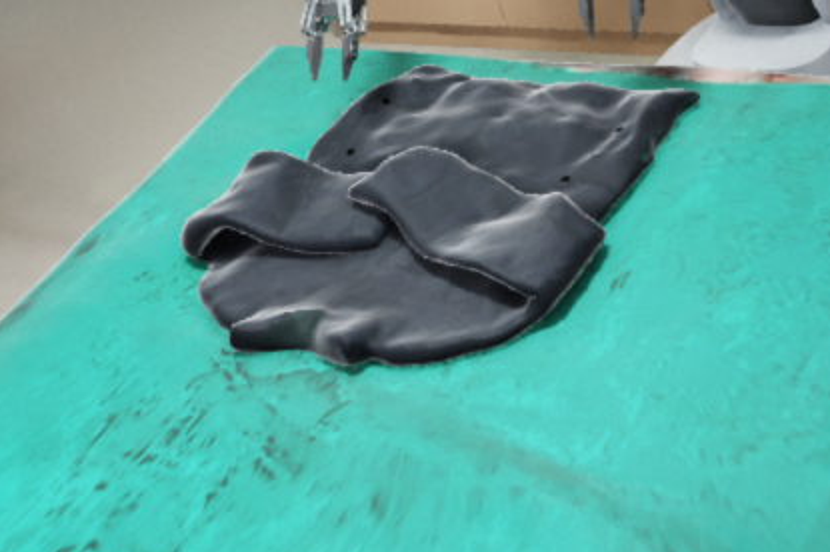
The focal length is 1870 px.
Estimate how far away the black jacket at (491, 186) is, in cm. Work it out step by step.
Actual size ≈ 66.6 cm
Opposite edges: (228, 330), (670, 90)
Size in the image = √((670 − 228)² + (330 − 90)²) = 503 px
Distance from the camera = focal length × actual size ÷ size in the image = 1870 × 66.6 ÷ 503 = 247.6 cm
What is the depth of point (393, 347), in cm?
227.1
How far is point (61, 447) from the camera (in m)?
2.393
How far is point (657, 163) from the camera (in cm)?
242.1
